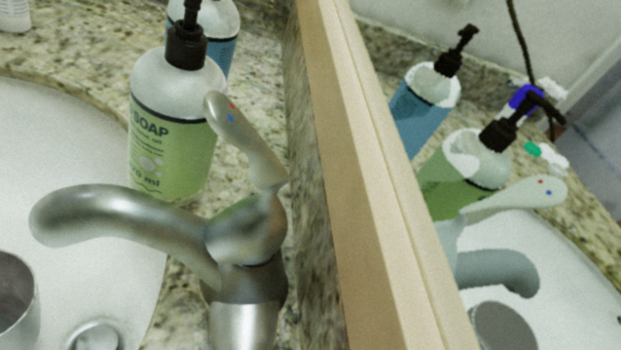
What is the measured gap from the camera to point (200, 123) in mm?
263

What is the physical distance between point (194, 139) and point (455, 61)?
182mm

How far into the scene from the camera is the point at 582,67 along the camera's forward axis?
128 millimetres

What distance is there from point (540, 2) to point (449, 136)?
0.220 feet

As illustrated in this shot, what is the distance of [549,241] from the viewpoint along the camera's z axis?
128 mm

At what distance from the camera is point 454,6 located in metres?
0.206

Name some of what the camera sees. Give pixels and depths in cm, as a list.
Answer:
- tap [131,215]: 21.9 cm

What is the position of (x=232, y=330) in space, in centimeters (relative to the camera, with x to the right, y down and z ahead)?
(-5.4, 10.7, 25.4)

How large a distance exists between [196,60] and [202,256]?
13.1cm

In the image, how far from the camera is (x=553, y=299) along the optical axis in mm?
122

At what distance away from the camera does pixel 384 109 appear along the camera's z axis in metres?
0.259

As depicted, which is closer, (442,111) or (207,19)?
(442,111)

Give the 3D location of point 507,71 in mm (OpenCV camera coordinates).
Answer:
(85, -45, 160)

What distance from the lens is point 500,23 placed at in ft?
0.555

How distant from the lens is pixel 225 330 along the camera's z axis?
255mm

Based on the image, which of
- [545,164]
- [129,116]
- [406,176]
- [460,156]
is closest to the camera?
[545,164]

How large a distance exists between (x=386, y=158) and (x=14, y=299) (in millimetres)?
364

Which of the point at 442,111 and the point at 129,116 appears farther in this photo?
the point at 129,116
